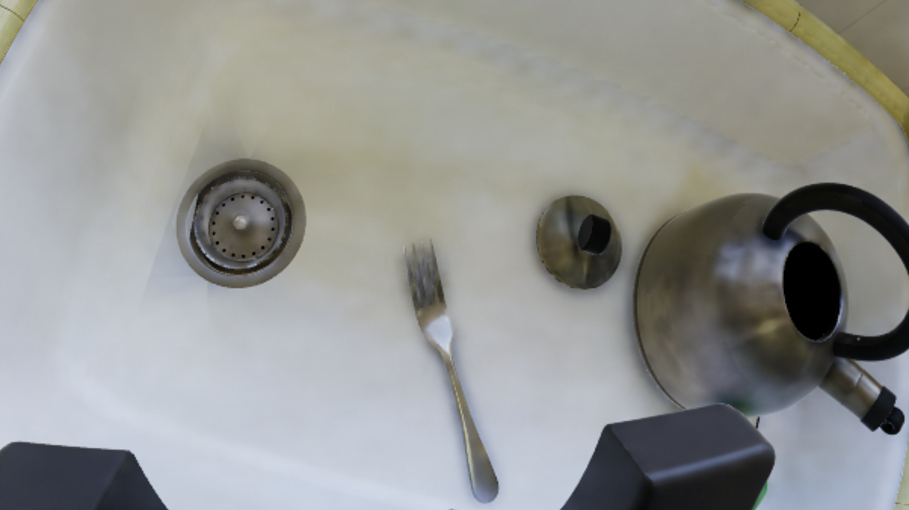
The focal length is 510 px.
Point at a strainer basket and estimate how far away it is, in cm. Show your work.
Pixel: (248, 211)
Edge pixels: (206, 257), (274, 189)
Size in pixels = √((274 − 206)² + (257 − 189)²) = 96 px
Real size ≈ 7.6 cm
Distance from the camera = focal length × real size ÷ size in pixels = 510 × 7.6 ÷ 96 = 40.4 cm
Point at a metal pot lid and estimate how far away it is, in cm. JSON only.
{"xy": [588, 260], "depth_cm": 38.6}
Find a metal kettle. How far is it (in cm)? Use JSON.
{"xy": [760, 310], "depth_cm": 27.7}
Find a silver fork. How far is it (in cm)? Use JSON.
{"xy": [480, 485], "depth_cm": 36.2}
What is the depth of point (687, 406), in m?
0.363
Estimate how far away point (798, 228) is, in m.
0.284
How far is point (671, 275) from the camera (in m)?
0.342
